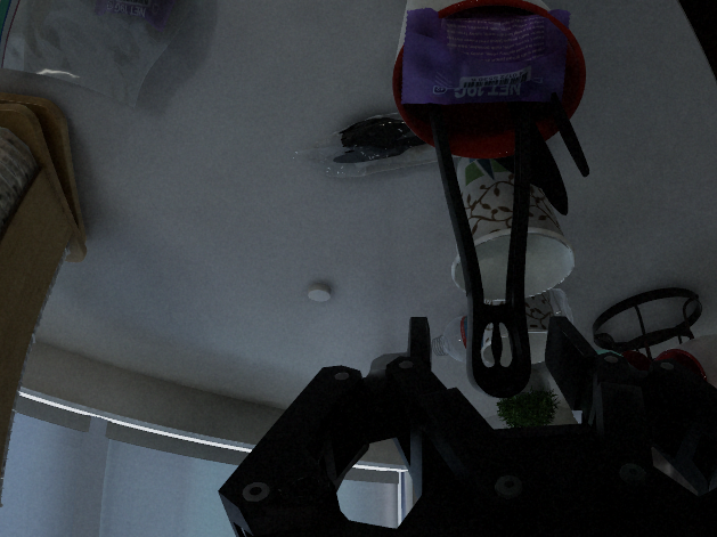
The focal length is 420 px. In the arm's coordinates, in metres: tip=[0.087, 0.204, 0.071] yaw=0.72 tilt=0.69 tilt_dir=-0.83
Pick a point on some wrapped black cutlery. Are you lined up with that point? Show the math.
Wrapped black cutlery: pixel (351, 152)
Spot straight below the gripper: (484, 323)
Offset right in the image ≈ -0.072 m
Offset up in the image ≈ -0.055 m, after correcting for the viewing angle (in raw pixels, the point is above the landing spot)
Image right, in the arm's axes = (cos(yaw), sin(yaw)) = (cos(0.72), sin(0.72)) = (0.752, 0.659)
Image up, in the arm's axes = (-sin(yaw), cos(yaw)) = (-0.659, 0.752)
Move = offset right * image right + offset up * image up = -0.072 * (0.752, 0.659) + (-0.055) * (-0.659, 0.752) = (-0.018, -0.089) m
Goal = tip + move = (0.087, 0.204) + (-0.018, -0.089) = (0.069, 0.115) m
Length of the move = sqrt((-0.018)^2 + (-0.089)^2) = 0.091 m
Lined up (within 0.02 m)? 0.091 >= 0.02, so no
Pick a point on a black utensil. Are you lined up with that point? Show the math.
Black utensil: pixel (562, 119)
Spot straight below the gripper: (484, 323)
Offset right in the image ≈ 0.037 m
Offset up in the image ≈ 0.051 m
Image right, in the arm's axes = (cos(yaw), sin(yaw)) = (cos(0.72), sin(0.72)) = (0.752, 0.659)
Image up, in the arm's axes = (-sin(yaw), cos(yaw)) = (-0.659, 0.752)
Move = offset right * image right + offset up * image up = 0.037 * (0.752, 0.659) + 0.051 * (-0.659, 0.752) = (-0.006, 0.063) m
Goal = tip + move = (0.087, 0.204) + (-0.006, 0.063) = (0.081, 0.267) m
Length of the move = sqrt((-0.006)^2 + 0.063^2) = 0.063 m
Lined up (within 0.02 m)? 0.063 >= 0.02, so no
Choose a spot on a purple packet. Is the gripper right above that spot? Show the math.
Purple packet: pixel (502, 66)
Spot straight below the gripper: (484, 323)
Offset right in the image ≈ 0.008 m
Offset up in the image ≈ 0.074 m
Image right, in the arm's axes = (cos(yaw), sin(yaw)) = (cos(0.72), sin(0.72)) = (0.752, 0.659)
Image up, in the arm's axes = (-sin(yaw), cos(yaw)) = (-0.659, 0.752)
Move = offset right * image right + offset up * image up = 0.008 * (0.752, 0.659) + 0.074 * (-0.659, 0.752) = (-0.043, 0.061) m
Goal = tip + move = (0.087, 0.204) + (-0.043, 0.061) = (0.044, 0.265) m
Length of the move = sqrt((-0.043)^2 + 0.061^2) = 0.075 m
Lined up (within 0.02 m)? 0.075 >= 0.02, so no
